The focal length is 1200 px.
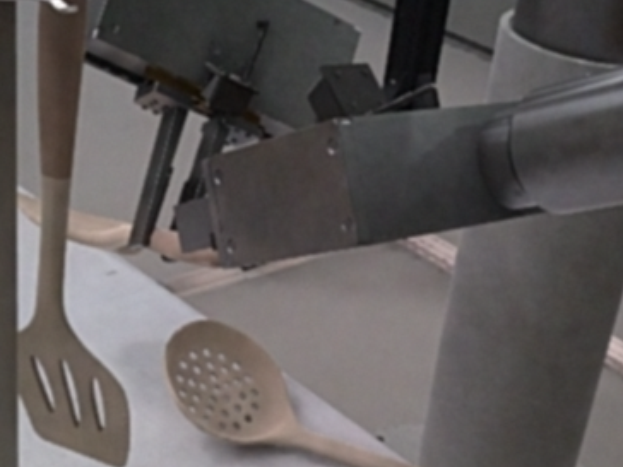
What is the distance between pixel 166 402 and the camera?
89.4cm

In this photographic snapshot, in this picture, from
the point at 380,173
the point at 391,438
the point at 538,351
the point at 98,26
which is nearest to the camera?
the point at 380,173

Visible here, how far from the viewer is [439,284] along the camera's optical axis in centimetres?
240.3

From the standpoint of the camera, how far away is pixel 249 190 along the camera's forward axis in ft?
1.453

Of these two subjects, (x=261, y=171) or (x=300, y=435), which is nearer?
(x=261, y=171)

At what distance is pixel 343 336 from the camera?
7.188 ft

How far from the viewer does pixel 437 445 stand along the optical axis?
1.168 m

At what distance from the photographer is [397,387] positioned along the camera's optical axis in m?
2.063

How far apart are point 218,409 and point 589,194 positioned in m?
0.506

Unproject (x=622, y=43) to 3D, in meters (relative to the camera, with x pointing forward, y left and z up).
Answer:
(0.943, -0.244, 0.149)

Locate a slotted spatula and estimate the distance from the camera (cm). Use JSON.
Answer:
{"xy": [60, 67], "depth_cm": 55.7}

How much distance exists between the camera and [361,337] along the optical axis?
7.195 ft

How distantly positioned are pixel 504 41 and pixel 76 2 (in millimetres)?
527

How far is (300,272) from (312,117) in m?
1.618

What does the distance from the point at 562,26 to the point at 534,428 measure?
0.378 metres

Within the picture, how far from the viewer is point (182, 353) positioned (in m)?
0.878

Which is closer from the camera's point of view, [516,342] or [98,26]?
[98,26]

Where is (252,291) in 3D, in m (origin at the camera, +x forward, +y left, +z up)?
(2.295, 0.113, -0.111)
